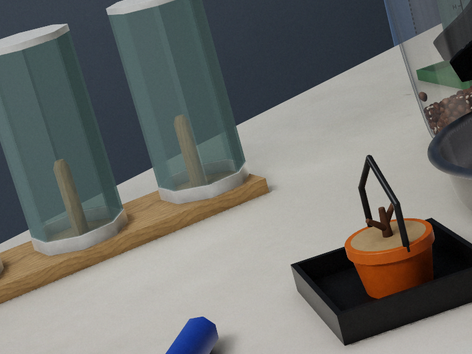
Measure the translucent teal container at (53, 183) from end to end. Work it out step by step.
Actual size: about 18.7 cm
Opposite edges: (17, 33), (86, 248)
Size in the image = sqrt((86 - 17)^2 + (248 - 33)^2) = 226 px
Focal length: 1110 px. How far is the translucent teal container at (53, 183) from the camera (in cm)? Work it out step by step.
Depth = focal length * actual size / size in the image = 1110 * 18.7 / 226 = 91.8 cm
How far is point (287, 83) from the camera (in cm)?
181.4
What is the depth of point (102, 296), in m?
0.848
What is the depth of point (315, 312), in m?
0.711
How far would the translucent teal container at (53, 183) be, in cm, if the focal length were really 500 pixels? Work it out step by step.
Depth = focal length * actual size / size in the image = 500 * 18.7 / 226 = 41.4 cm
